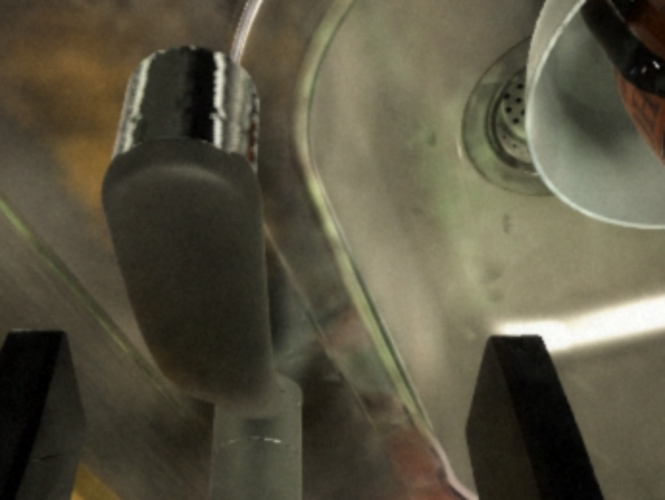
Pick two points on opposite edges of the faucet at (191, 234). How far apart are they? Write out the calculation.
Physical size ~ 2.4 cm
Edges: (111, 241), (262, 229)
Size in the image = sqrt((262 - 111)**2 + (241 - 229)**2) = 151 px
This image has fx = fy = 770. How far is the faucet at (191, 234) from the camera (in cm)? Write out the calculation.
Distance = focal length * physical size / size in the image = 770 * 2.4 / 151 = 12.2 cm
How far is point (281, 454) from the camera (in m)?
0.353
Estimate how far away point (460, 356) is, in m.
0.544
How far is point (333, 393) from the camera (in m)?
0.395
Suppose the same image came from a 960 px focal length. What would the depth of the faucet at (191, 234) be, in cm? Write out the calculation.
Distance = focal length * physical size / size in the image = 960 * 2.4 / 151 = 15.3 cm
